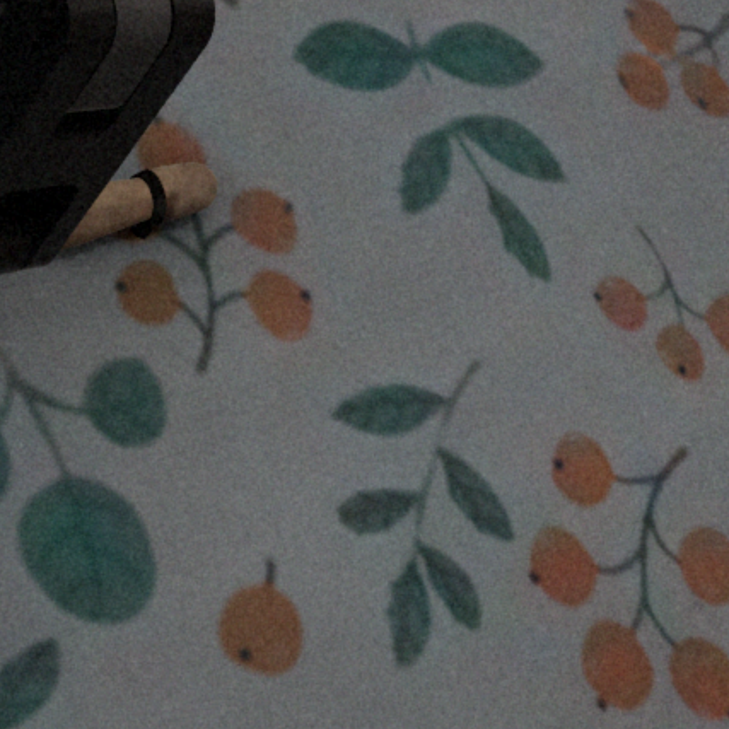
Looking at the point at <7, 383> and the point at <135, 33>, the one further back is the point at <7, 383>.
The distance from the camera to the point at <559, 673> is 0.52 metres.
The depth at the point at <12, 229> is 0.30 metres.
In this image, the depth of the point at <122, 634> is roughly 0.47 metres.
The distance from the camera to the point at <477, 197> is 0.58 metres.
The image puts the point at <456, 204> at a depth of 0.57 metres.
